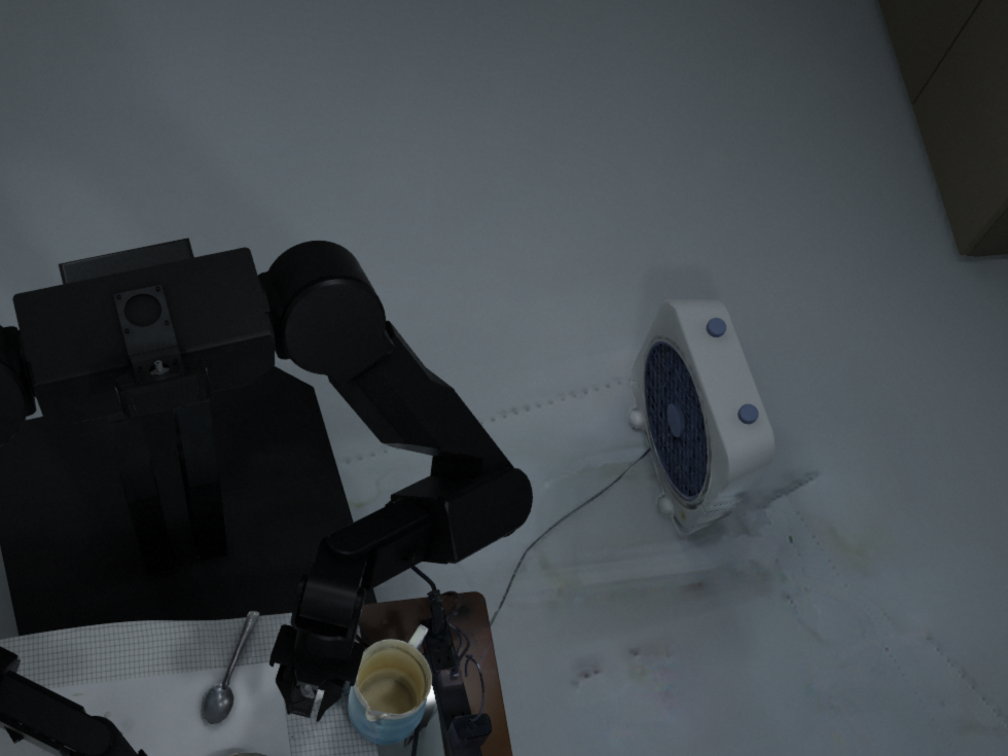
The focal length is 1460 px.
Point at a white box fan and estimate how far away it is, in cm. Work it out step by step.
Location: (675, 419)
Edge pixels: (658, 342), (693, 497)
Span in the image = √((693 - 658)² + (497 - 342)²) = 159 px
True span ≈ 30.9 cm
Distance = focal length × true span / span in the image = 1460 × 30.9 / 159 = 283.7 cm
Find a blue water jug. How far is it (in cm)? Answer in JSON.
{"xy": [388, 676], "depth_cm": 203.3}
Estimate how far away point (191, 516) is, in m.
2.409
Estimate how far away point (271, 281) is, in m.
1.658
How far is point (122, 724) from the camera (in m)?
1.988
